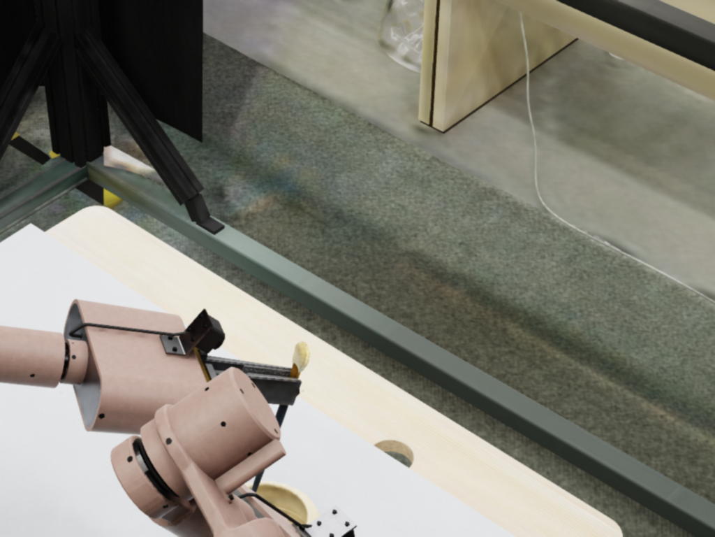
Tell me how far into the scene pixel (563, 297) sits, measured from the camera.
approx. 2.88 m
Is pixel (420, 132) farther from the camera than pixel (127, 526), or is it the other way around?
pixel (420, 132)
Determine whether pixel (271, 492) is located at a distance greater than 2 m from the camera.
no
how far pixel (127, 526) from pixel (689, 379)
approx. 1.34 m
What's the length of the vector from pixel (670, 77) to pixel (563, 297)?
approx. 0.43 m
